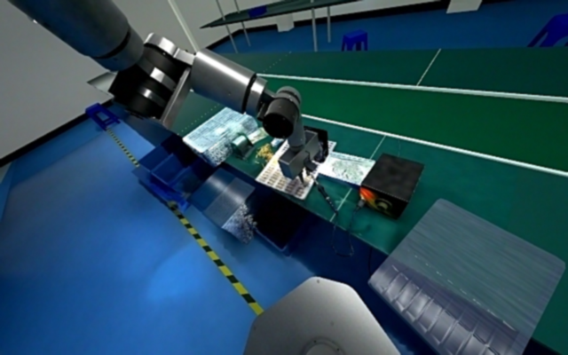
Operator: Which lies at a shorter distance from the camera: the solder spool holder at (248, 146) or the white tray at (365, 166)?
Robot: Looks like the white tray.
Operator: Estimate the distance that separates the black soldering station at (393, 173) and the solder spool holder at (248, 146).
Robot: About 26.5 inches.
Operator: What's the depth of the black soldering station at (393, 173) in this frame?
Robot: Around 19.9 inches.
